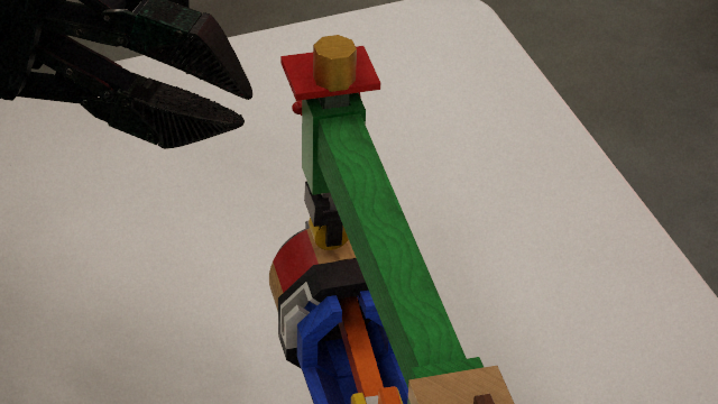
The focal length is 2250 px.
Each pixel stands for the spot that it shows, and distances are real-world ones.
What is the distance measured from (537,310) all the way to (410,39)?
0.32 meters

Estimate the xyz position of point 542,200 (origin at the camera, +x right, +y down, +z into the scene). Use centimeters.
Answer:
(12.8, -0.1, 157.5)

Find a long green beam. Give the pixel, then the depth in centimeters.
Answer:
(348, 156), 120.8 centimeters

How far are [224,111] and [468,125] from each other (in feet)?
1.20

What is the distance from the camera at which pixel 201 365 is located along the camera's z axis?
56.63 inches

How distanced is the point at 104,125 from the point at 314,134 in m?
0.42

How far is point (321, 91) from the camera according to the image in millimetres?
1227

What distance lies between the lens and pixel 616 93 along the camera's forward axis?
3017 millimetres

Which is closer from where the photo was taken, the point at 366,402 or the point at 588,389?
the point at 366,402

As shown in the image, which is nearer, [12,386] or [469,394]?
[469,394]

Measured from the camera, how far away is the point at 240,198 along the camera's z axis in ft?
5.15

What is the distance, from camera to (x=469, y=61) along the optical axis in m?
1.70

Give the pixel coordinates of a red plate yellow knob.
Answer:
(334, 69)

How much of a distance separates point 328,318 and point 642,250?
0.34 m

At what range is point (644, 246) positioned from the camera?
153.9cm

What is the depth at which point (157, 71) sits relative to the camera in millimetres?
1683

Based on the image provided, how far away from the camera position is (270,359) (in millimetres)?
1444

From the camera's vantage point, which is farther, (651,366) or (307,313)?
(651,366)

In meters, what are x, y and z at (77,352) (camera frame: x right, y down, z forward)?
(-0.181, 0.097, 1.445)
